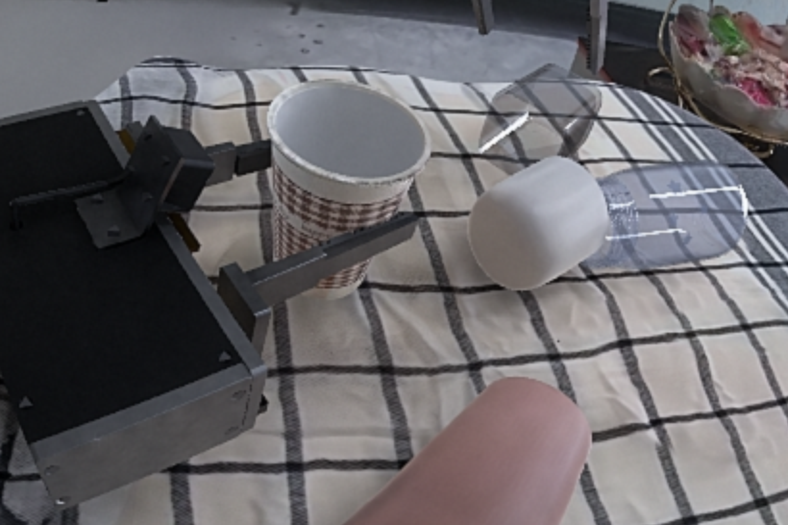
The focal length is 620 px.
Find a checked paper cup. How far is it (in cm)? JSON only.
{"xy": [343, 135], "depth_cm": 31.1}
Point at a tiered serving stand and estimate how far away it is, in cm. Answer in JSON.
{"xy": [752, 83], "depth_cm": 61.2}
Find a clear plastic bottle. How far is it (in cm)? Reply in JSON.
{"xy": [710, 202], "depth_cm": 33.9}
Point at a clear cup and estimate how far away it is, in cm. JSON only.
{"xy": [556, 108], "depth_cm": 40.2}
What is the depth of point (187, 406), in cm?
17.4
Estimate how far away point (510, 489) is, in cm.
19.4
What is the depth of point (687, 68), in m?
0.65
